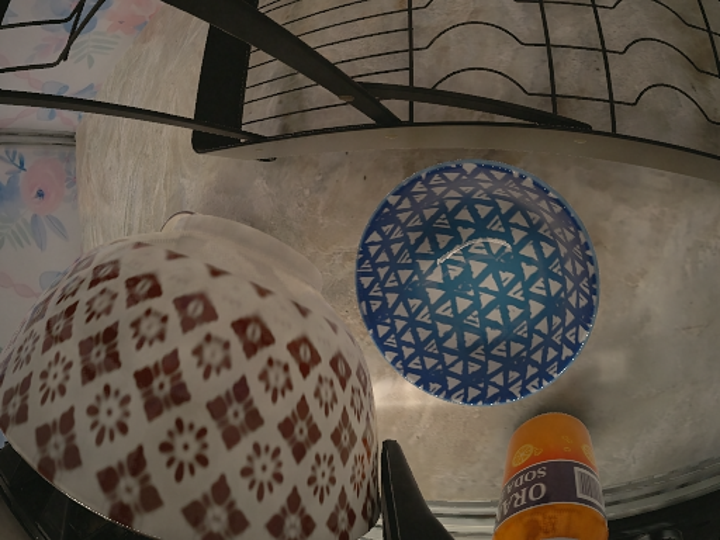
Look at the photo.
Q1. How far are the tips of the gripper jaws from the blue patterned bowl at (498,279)?
A1. About 12.7 cm

Q2. If you want to line up with the black dish rack at (207,134), is it a left or a right move?
A2. Left

Q3. Is the black dish rack at (207,134) still farther away than 40 cm along the line the tool tip is pointing? Answer yes or no.
A3. No

